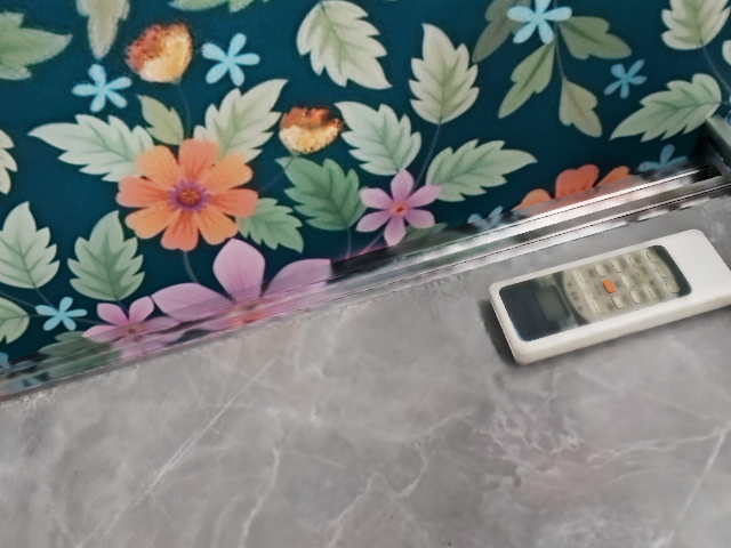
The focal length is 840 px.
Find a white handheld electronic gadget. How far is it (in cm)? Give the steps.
Location: (666, 291)
Opposite edges: (501, 326), (723, 262)
Span in the image = sqrt((723 - 501)^2 + (326 - 262)^2) = 231 px
Physical span: about 13.4 cm
Distance from the camera = focal length * physical span / span in the image = 840 * 13.4 / 231 = 48.7 cm
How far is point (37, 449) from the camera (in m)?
0.508
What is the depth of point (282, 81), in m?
0.502
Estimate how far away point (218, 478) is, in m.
0.469
